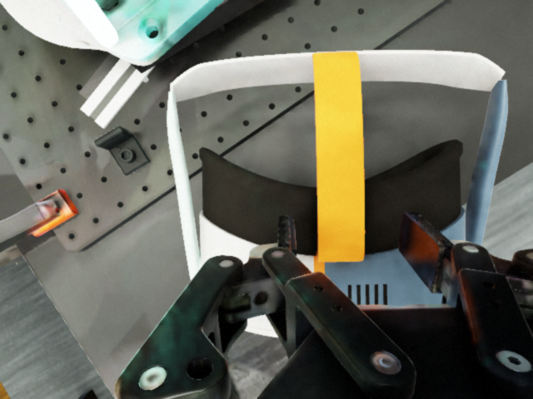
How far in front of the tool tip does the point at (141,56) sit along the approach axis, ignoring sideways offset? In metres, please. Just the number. 0.08
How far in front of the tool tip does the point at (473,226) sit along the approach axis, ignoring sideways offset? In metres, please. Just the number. 0.03
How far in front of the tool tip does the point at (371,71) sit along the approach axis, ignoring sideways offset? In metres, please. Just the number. 0.06
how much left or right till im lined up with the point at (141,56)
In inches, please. left 5
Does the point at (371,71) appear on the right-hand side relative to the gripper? Yes
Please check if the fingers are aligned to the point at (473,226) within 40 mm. No
